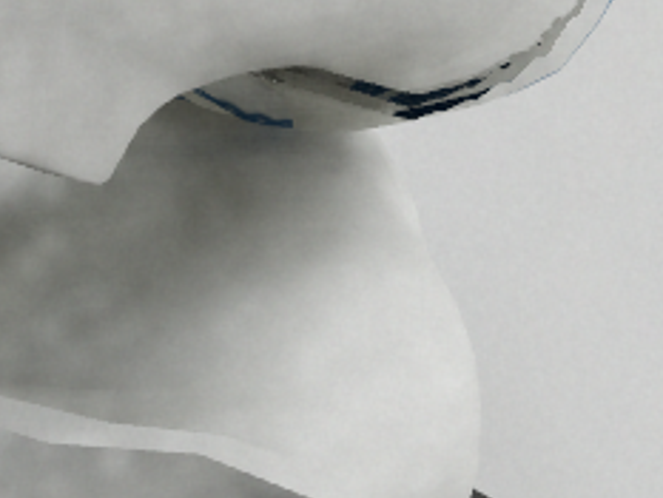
**Question:** Pixel (522, 374) and pixel (152, 428): distance? Use meters.
**Answer:** 0.334 metres

**Question:** Give me the range from the camera to pixel (613, 109). Use meters.
**Answer:** 0.464 metres

**Question:** Checking: how far is pixel (584, 240) from my camera right now? Use meters.
**Answer:** 0.426 metres

**Question:** How far is pixel (152, 428) from where the picture was taken? Use meters.
**Answer:** 0.053 metres

